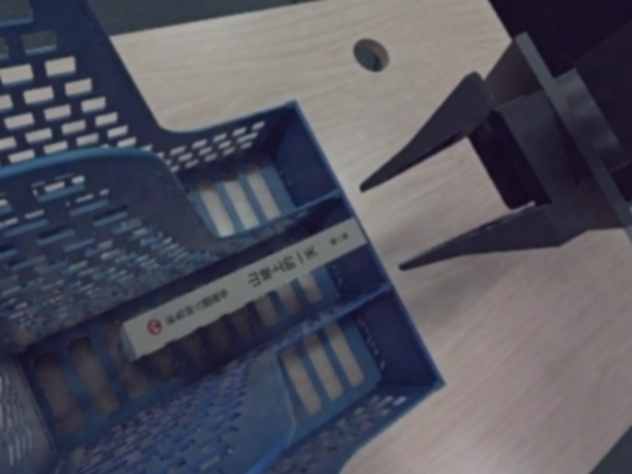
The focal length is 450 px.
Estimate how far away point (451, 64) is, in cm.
58.3
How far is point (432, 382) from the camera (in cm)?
34.3
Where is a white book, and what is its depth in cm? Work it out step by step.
Position in the image: (335, 238)
Opposite edges: (117, 347), (358, 226)
Size in pixels = √((358 − 117)² + (347 − 226)²) = 270 px
Physical size ≈ 13.5 cm
Distance = focal length × physical size / size in pixels = 450 × 13.5 / 270 = 22.5 cm
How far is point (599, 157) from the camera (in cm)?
21.7
